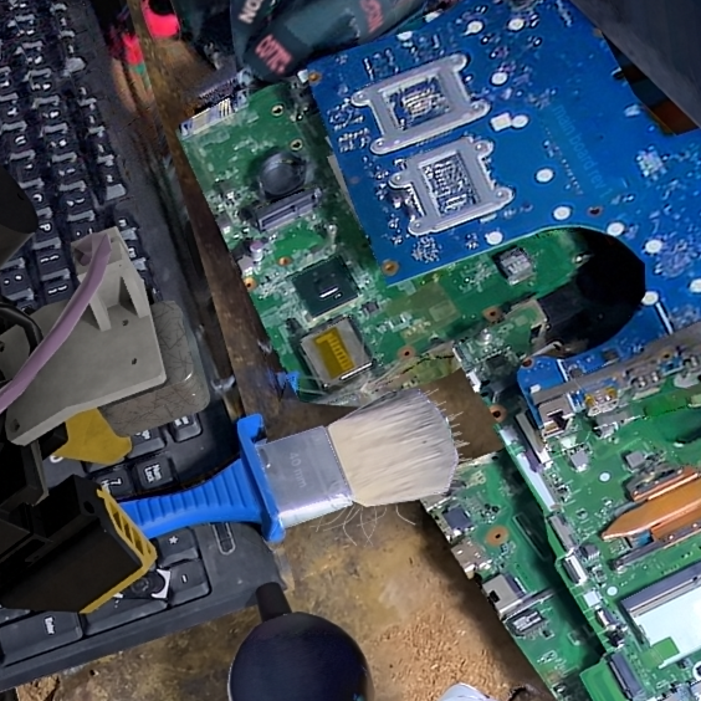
### what's the real distance the blue handled paint brush at x=408, y=458 to the blue circuit board at x=497, y=103
Roughly is fine.
8 inches

### From the viewpoint of this shot, is the surface at x=275, y=297 under 33 inches away?
no

### Looking at this photo, what's the depth of the surface at x=512, y=624? Roughly is fine.
42 inches

### What is the direct line distance between the surface at x=512, y=624 and the surface at x=275, y=297? Roughly is fine.
9 inches

